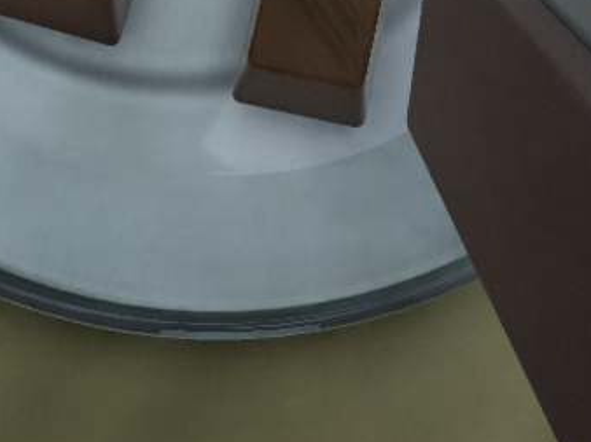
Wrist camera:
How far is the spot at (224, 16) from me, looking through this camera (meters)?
0.174 meters
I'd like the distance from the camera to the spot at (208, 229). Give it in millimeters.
168 millimeters
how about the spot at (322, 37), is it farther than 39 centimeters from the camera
no
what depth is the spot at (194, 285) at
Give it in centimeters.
16.2 centimeters
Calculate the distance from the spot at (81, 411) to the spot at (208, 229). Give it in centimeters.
3.6 centimeters
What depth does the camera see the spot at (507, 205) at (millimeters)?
72 millimeters
